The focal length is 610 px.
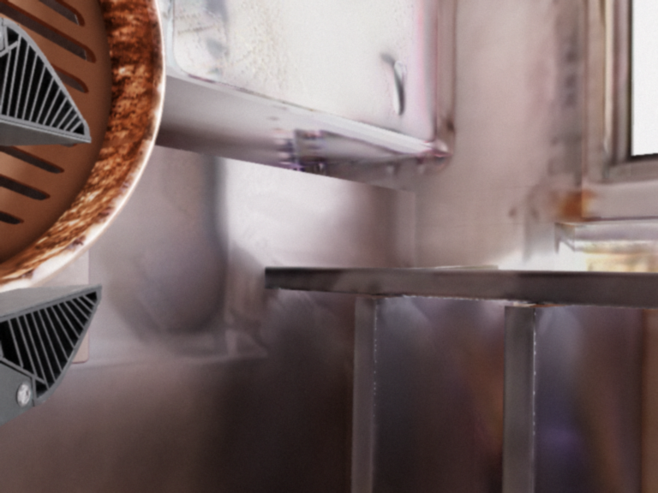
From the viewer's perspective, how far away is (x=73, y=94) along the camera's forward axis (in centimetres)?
27.3

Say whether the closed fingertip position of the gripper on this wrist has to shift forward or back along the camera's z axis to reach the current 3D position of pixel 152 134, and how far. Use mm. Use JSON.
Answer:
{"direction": "forward", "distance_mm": 70}

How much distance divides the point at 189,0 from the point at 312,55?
147mm

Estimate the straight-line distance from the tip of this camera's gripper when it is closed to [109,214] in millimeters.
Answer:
56

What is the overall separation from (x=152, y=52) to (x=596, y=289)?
336 millimetres

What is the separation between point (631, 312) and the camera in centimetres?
64.9

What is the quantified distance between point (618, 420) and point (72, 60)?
0.587 metres

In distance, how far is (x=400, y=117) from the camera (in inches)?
28.84

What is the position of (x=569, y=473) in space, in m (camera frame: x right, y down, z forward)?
(0.203, 0.192, 0.520)

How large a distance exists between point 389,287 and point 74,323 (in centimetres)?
40.7

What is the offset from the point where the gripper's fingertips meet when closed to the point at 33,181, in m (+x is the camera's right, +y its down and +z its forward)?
(-0.043, -0.024, 0.071)

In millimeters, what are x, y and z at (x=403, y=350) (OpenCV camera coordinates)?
(73, 102, 604)

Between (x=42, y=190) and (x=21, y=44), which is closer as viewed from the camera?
(x=21, y=44)

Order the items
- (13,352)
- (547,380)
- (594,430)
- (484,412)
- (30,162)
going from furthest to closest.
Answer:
(484,412)
(594,430)
(547,380)
(30,162)
(13,352)

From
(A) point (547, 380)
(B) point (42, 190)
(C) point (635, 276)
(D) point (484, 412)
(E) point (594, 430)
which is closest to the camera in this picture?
(B) point (42, 190)

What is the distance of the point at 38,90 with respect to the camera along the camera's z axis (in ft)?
0.508

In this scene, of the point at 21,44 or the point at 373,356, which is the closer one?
the point at 21,44

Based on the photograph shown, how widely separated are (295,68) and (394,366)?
1.005ft

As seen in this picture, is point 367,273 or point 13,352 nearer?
point 13,352

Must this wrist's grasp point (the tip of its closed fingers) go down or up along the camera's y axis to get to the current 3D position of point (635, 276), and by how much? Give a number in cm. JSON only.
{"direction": "down", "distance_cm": 2.4}

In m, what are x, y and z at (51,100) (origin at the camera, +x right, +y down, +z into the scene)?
(-0.073, -0.038, 0.162)

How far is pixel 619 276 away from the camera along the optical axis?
426 mm

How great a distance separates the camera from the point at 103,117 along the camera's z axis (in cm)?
28.3

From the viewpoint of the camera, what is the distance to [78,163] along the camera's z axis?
27.4cm

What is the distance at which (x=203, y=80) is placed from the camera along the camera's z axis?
0.528 metres

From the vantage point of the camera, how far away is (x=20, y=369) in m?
0.142

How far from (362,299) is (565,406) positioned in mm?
198
